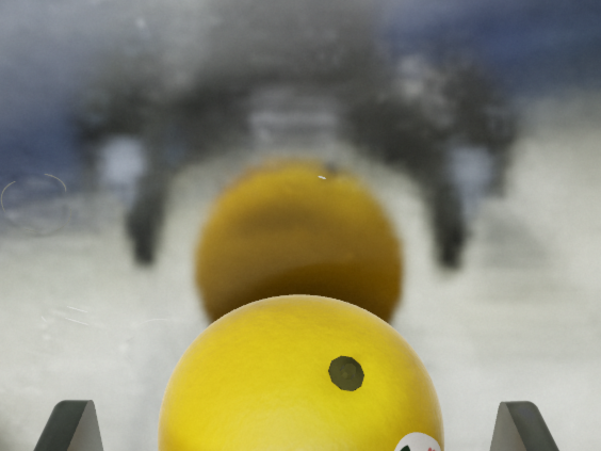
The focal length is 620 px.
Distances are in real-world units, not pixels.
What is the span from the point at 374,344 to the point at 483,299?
4.5 cm

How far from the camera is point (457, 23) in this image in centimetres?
11.7

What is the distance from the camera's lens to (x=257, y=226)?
0.14 metres

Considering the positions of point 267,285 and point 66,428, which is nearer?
point 66,428

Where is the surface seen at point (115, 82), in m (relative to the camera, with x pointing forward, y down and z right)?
(0.122, -0.028, -0.037)

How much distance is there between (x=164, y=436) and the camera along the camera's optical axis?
0.411 ft

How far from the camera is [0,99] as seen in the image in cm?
12.4

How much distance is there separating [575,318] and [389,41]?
0.09m

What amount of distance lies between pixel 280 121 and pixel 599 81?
0.06 metres

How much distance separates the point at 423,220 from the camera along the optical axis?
0.14 m

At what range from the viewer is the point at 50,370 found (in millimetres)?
169

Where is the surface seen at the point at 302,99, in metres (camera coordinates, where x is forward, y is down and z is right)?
(0.125, -0.025, 0.000)

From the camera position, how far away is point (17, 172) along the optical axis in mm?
134

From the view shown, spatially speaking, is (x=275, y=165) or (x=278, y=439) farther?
(x=275, y=165)

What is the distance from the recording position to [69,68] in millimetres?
120

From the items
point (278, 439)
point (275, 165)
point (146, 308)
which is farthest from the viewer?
point (146, 308)

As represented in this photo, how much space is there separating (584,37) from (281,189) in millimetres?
66

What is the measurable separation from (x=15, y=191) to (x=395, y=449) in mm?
96

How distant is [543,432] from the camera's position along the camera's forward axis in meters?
0.12

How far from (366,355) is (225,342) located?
2.8 centimetres

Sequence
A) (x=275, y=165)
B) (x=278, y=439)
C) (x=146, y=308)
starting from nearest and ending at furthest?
(x=278, y=439) < (x=275, y=165) < (x=146, y=308)

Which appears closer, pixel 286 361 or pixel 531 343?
pixel 286 361

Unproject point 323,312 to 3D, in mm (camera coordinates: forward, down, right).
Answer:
(127, 18, 5)
